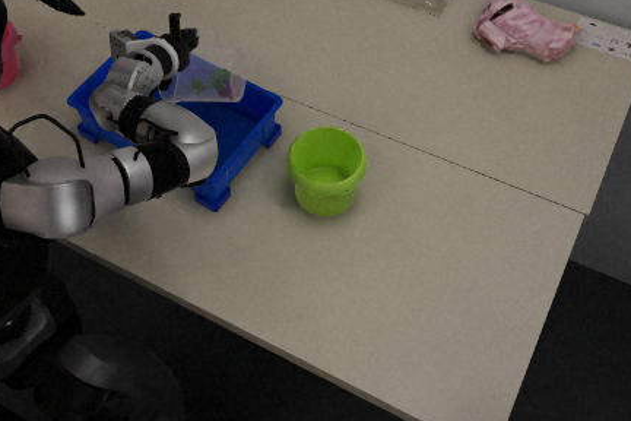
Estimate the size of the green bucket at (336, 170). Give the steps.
Real size: about 13.2 cm
Edges: (313, 128), (344, 210)
Size in pixels = sqrt((344 - 313)^2 + (210 - 128)^2) = 88 px
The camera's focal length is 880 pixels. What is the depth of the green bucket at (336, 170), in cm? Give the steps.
Distance from the camera = focal length * real size / size in pixels = 880 * 13.2 / 88 = 132.0 cm
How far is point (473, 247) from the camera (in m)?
1.288
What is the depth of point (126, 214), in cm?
136.5
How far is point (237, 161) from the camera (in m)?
1.361
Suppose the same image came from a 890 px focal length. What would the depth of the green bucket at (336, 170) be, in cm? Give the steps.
Distance from the camera = focal length * real size / size in pixels = 890 * 13.2 / 88 = 133.5 cm
